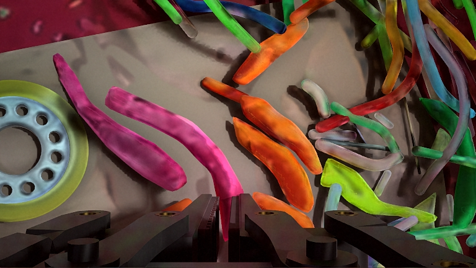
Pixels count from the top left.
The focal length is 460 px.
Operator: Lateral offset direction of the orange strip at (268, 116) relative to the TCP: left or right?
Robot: right
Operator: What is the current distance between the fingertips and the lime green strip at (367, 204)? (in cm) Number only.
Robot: 11.7
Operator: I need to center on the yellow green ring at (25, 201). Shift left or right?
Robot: left
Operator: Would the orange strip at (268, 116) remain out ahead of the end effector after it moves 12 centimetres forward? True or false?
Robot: False
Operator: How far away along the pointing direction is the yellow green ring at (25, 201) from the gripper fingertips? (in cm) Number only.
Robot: 2.7
